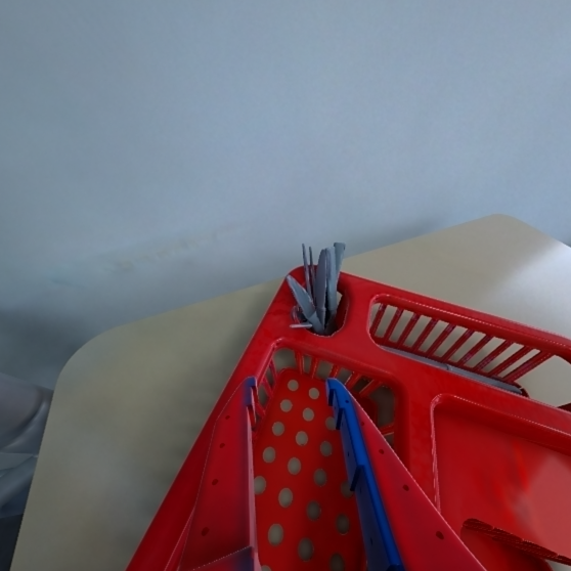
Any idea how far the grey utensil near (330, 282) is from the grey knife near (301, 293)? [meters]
around 0.036 m
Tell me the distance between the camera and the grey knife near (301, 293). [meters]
around 0.166 m
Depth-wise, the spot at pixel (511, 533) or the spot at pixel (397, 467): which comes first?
the spot at pixel (397, 467)
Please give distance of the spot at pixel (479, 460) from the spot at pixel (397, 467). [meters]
around 0.123 m
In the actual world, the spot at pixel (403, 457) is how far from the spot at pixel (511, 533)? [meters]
around 0.070 m
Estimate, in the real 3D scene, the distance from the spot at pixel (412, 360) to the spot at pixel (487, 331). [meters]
around 0.090 m
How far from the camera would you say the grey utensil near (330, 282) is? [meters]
around 0.186 m
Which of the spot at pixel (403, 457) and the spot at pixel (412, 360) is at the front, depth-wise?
the spot at pixel (403, 457)
